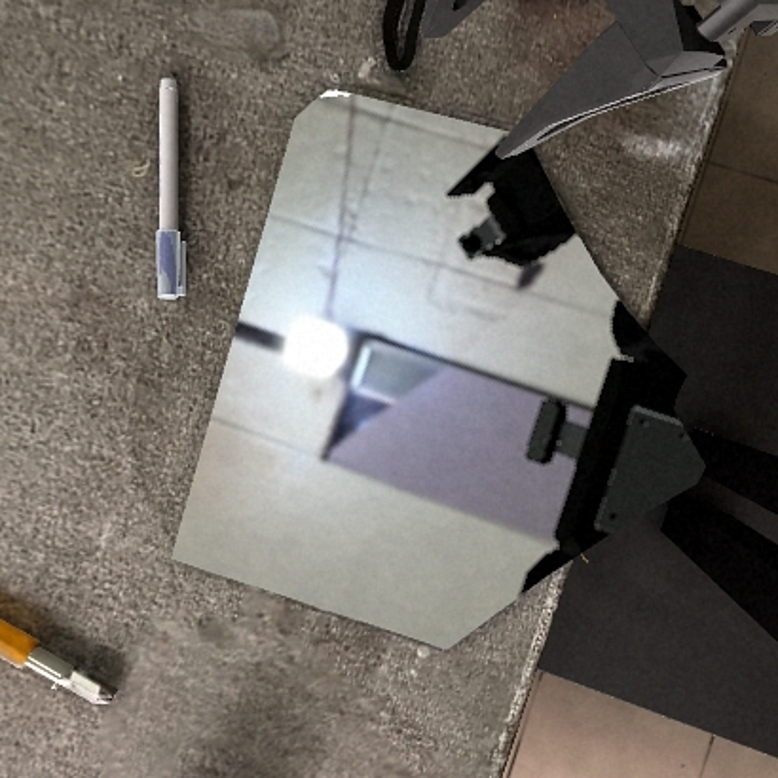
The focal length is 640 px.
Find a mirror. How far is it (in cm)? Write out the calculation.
Position in the image: (498, 380)
Edge pixels: (403, 635), (538, 157)
Apparent span = √((538 - 403)² + (635 - 157)²) = 497 px
True span ≈ 29.2 cm
Depth = focal length · true span / apparent span = 640 · 29.2 / 497 = 37.6 cm
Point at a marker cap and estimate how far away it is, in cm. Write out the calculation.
Position in the image: (167, 255)
Edge pixels: (170, 230), (170, 297)
Apparent span = 297 - 230 = 67 px
True span ≈ 4.1 cm
Depth = focal length · true span / apparent span = 640 · 4.1 / 67 = 39.2 cm
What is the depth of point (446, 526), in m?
0.377
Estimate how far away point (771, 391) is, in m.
0.855
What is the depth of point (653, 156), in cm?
38.0
